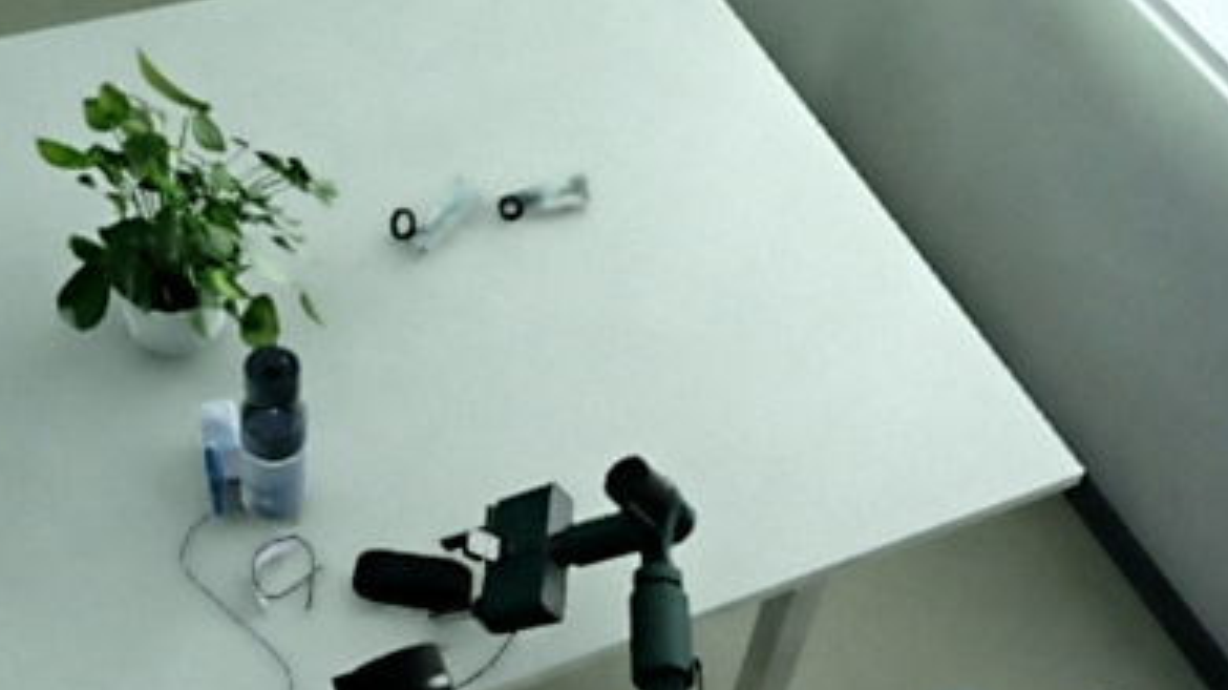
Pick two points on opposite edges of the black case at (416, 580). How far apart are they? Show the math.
Physical size ~ 13.1 cm
Edges: (353, 571), (472, 588)
Apparent size = sqrt((472 - 353)**2 + (588 - 571)**2) = 120 px
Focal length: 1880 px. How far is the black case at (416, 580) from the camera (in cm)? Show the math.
Distance from the camera = focal length * physical size / apparent size = 1880 * 13.1 / 120 = 205.2 cm
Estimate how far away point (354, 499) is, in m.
2.139
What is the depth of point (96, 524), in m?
2.111
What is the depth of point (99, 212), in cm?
244.1
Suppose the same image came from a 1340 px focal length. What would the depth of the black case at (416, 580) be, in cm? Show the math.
Distance from the camera = focal length * physical size / apparent size = 1340 * 13.1 / 120 = 146.3 cm
